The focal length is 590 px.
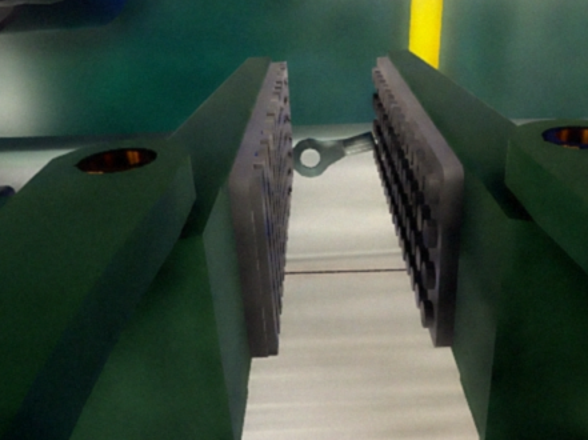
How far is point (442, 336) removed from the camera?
0.06 metres

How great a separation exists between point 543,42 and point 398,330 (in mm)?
107

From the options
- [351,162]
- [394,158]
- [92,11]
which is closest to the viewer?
[394,158]

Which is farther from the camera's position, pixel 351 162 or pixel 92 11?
pixel 351 162

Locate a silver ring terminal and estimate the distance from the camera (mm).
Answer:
(335,148), 125 mm

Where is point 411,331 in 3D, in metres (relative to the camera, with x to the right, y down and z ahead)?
(0.042, 0.040, 0.205)

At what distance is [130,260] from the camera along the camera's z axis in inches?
1.32

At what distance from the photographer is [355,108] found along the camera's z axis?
194mm

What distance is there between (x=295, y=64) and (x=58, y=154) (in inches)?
3.13

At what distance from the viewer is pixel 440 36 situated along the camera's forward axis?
0.19 metres

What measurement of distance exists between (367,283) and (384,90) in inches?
4.38

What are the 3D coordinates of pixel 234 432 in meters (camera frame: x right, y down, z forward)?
(-0.005, 0.019, 0.053)

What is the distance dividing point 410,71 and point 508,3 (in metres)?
0.11

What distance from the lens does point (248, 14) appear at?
7.32 inches

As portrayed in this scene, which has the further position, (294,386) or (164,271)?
(294,386)

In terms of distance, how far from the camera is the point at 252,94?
0.287 ft

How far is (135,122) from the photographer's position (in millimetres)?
198

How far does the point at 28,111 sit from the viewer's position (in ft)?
0.65
